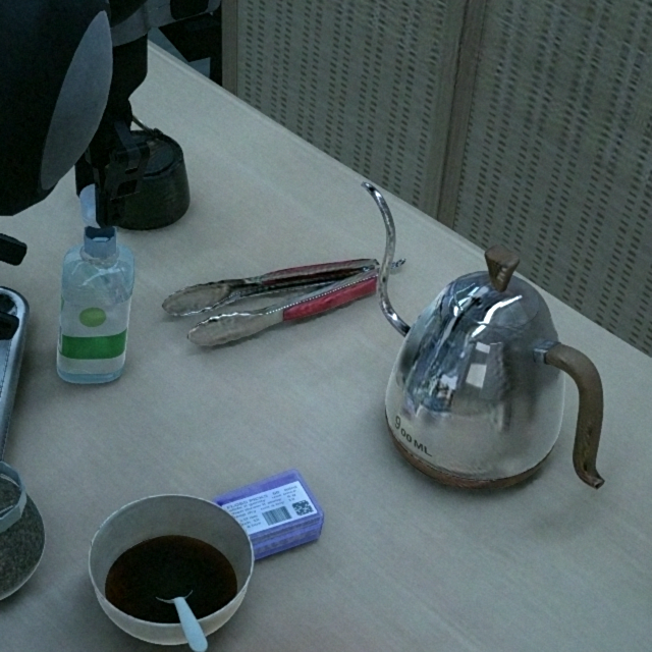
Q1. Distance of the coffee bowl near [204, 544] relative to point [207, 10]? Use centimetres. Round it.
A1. 39

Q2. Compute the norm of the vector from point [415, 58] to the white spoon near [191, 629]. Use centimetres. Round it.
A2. 131

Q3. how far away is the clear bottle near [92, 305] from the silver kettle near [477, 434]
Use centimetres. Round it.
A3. 33

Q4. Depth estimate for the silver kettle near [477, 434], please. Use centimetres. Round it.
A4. 111

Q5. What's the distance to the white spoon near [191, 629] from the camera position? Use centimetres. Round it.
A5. 95

